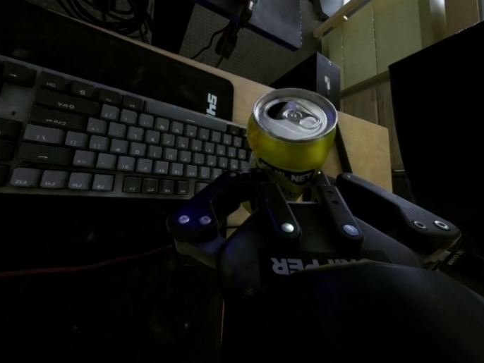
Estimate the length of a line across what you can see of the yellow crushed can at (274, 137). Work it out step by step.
True span ≈ 5.6 cm
Edges: (246, 127), (327, 156)
Apparent span = √((327 − 246)² + (156 − 127)²) = 86 px
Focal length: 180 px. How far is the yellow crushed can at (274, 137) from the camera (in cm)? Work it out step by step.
Depth = focal length × true span / apparent span = 180 × 5.6 / 86 = 11.7 cm
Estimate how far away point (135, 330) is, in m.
0.225
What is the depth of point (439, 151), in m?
0.349
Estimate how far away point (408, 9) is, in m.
1.217
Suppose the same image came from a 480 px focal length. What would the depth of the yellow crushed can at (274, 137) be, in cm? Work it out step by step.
Depth = focal length × true span / apparent span = 480 × 5.6 / 86 = 31.3 cm
